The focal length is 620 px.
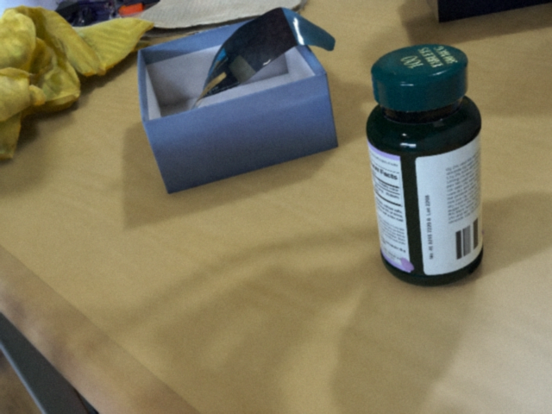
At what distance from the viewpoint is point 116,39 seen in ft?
2.199

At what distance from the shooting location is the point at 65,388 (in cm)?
87.5

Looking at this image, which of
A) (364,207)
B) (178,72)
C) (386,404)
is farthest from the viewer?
(178,72)

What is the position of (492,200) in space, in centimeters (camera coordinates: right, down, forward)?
(12.3, -0.4, 34.9)

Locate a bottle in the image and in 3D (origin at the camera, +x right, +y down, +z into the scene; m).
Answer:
(447, 221), at (0.076, 0.006, 0.275)

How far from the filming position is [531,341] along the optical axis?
263 millimetres

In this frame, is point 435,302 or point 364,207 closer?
point 435,302

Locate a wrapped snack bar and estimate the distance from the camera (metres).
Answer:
(252, 44), 0.457 metres

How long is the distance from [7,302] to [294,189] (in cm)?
18.8

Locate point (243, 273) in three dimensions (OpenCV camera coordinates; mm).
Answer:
(-18, 37, 338)

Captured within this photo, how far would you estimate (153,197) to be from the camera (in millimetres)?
426

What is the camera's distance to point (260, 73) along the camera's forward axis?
55.4cm

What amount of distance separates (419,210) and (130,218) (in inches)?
8.24

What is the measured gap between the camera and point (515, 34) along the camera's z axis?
0.537m

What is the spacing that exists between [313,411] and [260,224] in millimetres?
142

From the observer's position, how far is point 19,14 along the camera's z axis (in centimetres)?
60.1

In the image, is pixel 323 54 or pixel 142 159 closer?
pixel 142 159

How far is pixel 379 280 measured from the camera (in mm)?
312

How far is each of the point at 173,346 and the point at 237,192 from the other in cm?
13.5
